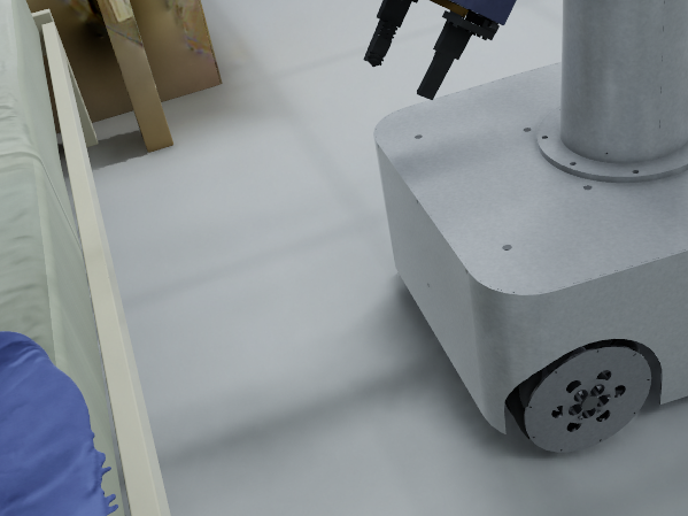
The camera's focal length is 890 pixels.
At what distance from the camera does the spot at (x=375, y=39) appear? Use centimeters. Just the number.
79.0
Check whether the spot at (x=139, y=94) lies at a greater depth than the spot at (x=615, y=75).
yes
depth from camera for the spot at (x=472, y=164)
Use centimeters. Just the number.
131.8
